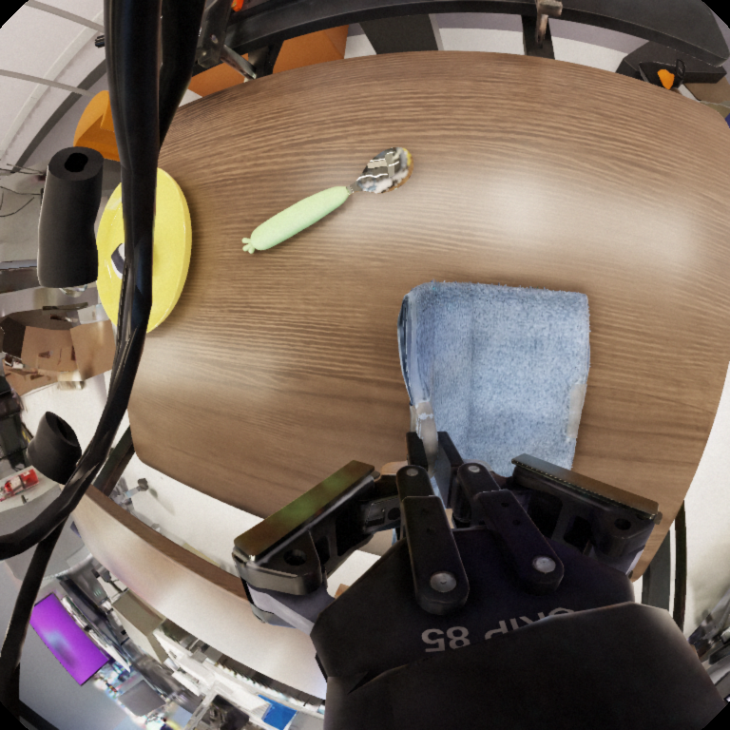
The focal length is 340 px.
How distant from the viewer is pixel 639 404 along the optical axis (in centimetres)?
19.6

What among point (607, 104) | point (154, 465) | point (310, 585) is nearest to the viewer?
point (310, 585)

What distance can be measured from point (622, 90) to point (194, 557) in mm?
479

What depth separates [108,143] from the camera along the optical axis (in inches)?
32.00

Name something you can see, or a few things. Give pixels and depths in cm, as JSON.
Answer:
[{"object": "green handled spoon", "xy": [390, 171], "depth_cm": 21.6}]

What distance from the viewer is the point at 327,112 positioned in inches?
8.76

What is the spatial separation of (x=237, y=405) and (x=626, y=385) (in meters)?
0.33

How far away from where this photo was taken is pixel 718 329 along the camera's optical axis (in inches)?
6.33

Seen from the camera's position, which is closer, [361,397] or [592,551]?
[592,551]

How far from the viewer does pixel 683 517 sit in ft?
0.60

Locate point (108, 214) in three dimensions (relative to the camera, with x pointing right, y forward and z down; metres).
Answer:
(-0.309, 0.304, -0.182)

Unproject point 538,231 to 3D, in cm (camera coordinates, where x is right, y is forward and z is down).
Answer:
(11.7, 19.8, -9.0)

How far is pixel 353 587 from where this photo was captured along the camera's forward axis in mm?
71

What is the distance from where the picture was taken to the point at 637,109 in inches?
5.75

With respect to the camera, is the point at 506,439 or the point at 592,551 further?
the point at 506,439

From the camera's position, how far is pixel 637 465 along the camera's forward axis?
203mm

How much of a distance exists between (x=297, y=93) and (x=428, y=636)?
343 millimetres

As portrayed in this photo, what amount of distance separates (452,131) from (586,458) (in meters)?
0.26
